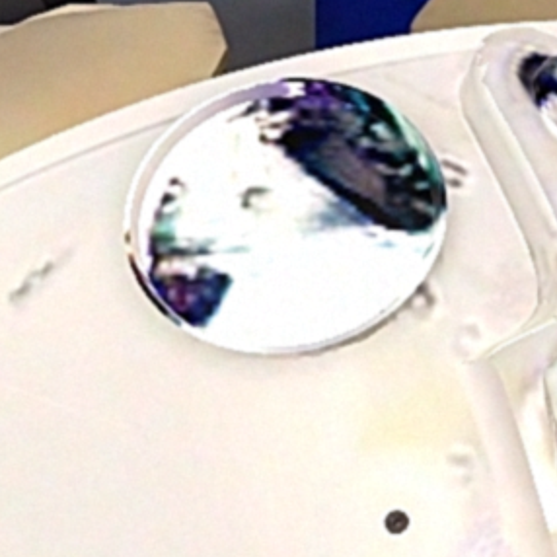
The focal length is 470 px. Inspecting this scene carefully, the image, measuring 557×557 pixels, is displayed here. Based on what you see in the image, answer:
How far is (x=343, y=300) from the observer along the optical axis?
128 mm

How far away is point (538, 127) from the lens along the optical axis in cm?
11.8

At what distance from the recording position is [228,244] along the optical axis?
133mm

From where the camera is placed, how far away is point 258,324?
0.417 feet

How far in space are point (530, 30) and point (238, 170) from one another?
110 millimetres

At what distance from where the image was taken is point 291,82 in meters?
0.141

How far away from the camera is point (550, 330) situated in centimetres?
10.4

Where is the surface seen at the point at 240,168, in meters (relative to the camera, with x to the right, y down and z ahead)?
(-0.012, -0.033, 0.140)

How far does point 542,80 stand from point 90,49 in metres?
0.377

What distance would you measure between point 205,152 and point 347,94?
4.8cm

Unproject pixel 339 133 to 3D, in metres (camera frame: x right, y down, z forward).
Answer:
(0.019, -0.045, 0.142)

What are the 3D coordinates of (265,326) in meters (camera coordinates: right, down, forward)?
(-0.003, 0.013, 0.127)

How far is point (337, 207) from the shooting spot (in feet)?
0.444

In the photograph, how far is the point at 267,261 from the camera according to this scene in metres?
0.132

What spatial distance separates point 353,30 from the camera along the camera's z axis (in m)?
0.818

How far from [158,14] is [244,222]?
34.7 cm
